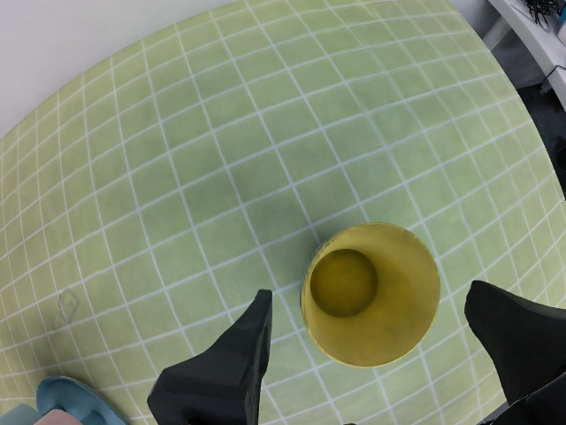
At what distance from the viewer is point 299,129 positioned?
0.247 metres

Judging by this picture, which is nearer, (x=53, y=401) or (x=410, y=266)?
(x=410, y=266)

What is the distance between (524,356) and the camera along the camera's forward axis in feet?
0.219

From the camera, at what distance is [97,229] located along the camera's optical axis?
23.4cm

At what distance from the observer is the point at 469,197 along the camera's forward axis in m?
0.235

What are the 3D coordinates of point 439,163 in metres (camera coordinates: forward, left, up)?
(0.241, -0.159, 0.050)

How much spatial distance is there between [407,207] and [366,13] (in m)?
0.257

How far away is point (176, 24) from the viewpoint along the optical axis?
0.275 meters

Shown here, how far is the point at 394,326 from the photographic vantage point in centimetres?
14.9

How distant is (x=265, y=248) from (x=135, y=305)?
0.455 feet

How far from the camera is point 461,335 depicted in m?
0.213

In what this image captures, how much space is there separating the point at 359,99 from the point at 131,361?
0.350 metres

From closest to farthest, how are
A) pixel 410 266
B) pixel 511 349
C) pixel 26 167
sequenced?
pixel 511 349
pixel 410 266
pixel 26 167

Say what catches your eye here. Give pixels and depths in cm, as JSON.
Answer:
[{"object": "yellow cup", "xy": [379, 304], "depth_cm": 18.4}]

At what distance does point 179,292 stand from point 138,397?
132 millimetres

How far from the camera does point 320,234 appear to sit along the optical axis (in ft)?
0.759

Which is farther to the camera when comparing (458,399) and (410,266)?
(458,399)

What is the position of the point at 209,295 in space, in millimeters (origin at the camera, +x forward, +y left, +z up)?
(224, 64, -72)
